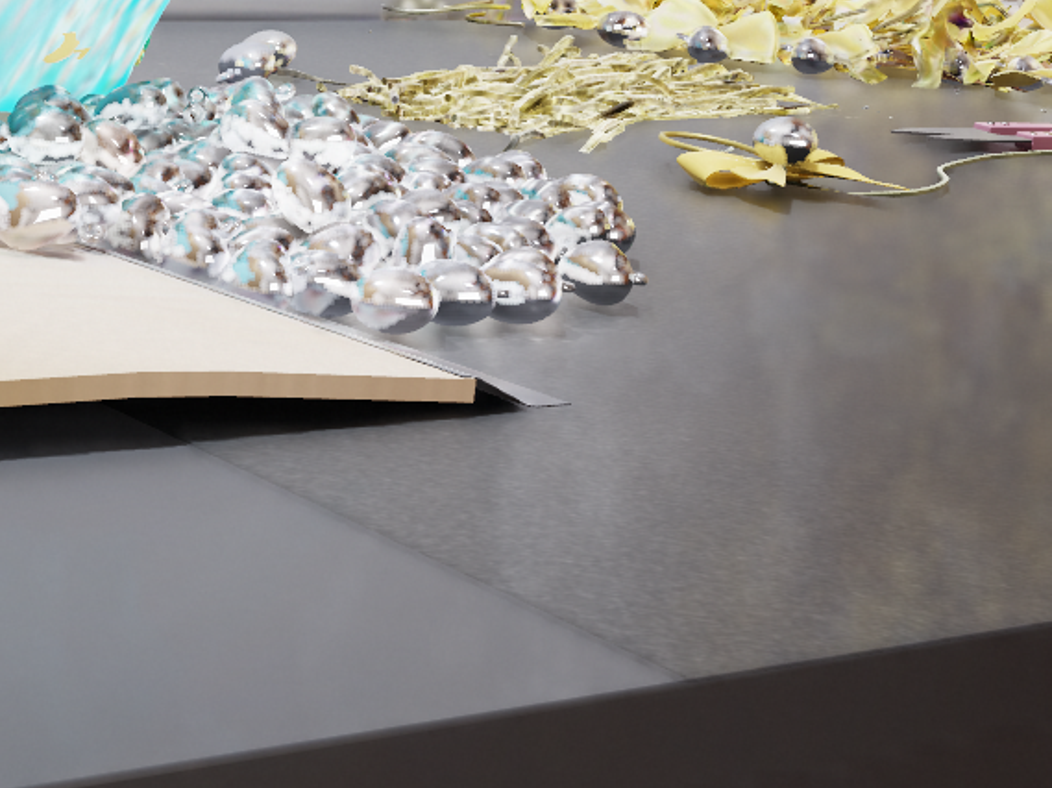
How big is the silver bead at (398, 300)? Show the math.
Actual size: about 1.6 cm
Edges: (351, 300), (437, 300)
Apparent size = 437 - 351 = 86 px
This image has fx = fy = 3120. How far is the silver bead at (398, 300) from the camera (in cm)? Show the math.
Depth = focal length * actual size / apparent size = 3120 * 1.6 / 86 = 58.0 cm
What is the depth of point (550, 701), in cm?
38.2
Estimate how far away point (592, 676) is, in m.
0.393
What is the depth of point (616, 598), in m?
0.426
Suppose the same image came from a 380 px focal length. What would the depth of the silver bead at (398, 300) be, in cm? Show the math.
Depth = focal length * actual size / apparent size = 380 * 1.6 / 86 = 7.1 cm
